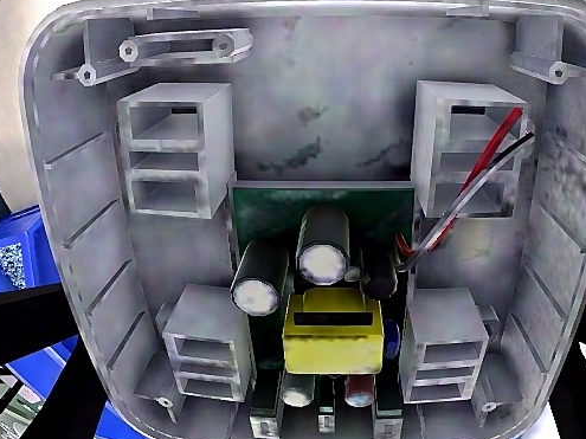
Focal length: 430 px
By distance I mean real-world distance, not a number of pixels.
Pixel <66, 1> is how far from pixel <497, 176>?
My estimate is 0.183 m.
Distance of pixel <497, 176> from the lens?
Looks like 0.059 m.
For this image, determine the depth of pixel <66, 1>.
0.154 m or so.
